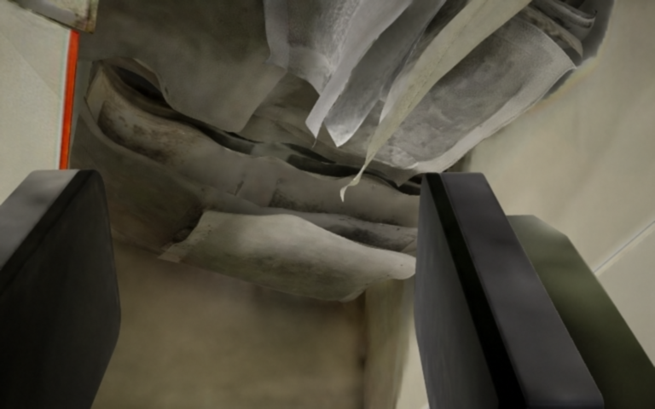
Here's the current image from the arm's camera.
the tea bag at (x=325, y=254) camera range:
233 millimeters.
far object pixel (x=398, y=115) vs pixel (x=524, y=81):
Pixel (x=524, y=81).
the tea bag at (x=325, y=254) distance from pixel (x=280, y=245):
16 millimeters.
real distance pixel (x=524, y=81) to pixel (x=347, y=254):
83 millimeters.
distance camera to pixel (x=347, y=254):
233 millimeters.
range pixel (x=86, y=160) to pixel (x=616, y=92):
159 millimeters.
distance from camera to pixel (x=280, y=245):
227 millimeters.
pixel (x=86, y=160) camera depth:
227 millimeters.
